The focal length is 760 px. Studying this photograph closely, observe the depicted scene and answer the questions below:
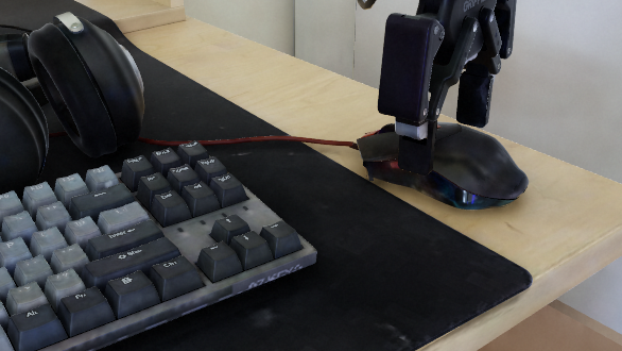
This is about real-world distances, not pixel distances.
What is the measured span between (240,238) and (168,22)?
1.738 feet

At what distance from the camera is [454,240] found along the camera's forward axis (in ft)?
1.512

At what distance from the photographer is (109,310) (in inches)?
14.16

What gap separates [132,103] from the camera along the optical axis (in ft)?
1.717

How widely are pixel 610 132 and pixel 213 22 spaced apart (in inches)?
26.27

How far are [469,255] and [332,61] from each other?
3.032ft

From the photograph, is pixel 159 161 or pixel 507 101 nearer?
pixel 159 161

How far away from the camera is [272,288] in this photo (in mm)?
416

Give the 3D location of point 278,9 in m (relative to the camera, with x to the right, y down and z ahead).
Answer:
(-0.059, -0.299, 1.358)

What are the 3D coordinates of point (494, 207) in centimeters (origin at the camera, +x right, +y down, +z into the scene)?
(11.9, 2.1, 50.2)

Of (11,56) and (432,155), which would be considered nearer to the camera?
(432,155)

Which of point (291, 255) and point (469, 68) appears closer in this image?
point (291, 255)

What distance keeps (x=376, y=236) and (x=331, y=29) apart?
0.897m

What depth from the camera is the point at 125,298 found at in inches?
14.30

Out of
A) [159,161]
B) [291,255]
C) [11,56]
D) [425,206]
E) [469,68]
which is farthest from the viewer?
[11,56]

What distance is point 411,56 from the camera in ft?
1.401

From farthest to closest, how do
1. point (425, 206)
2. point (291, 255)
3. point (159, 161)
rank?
point (425, 206) → point (159, 161) → point (291, 255)

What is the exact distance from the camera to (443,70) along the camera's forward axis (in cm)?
45.7

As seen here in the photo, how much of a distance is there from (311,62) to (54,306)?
1060mm

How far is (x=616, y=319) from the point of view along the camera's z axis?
38.42 inches

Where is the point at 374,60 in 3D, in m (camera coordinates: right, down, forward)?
(0.097, -0.177, 1.171)

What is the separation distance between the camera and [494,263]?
44.0 cm

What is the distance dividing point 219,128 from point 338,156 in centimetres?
10.3
